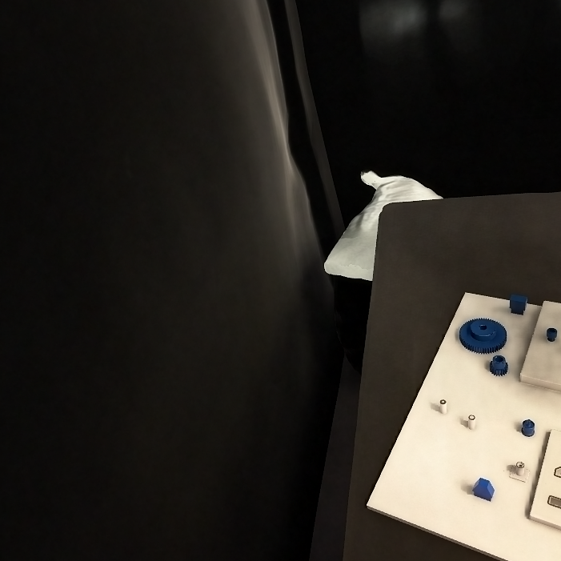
depth of the surface at [535, 280]
Answer in cm. -> about 87.7 centimeters
Please report the distance between the lens and the surface at [520, 496]. Answer in cm. -> about 60.9 centimeters
Where along the depth axis is the surface at [435, 402], counting from the camera? Answer in cm. -> about 72.6 centimeters
How far is the surface at [520, 496] located from the surface at [435, 402]? Answer in cm. -> about 15.1 centimeters
Is the gap between the camera and the surface at [496, 538] smaller than 40 centimeters? -> no
what is distance of the surface at [430, 538] to the camera
Answer in cm. -> about 60.0 centimeters
Tell which is farther away: the surface at [446, 464] or the surface at [488, 345]. -> the surface at [488, 345]
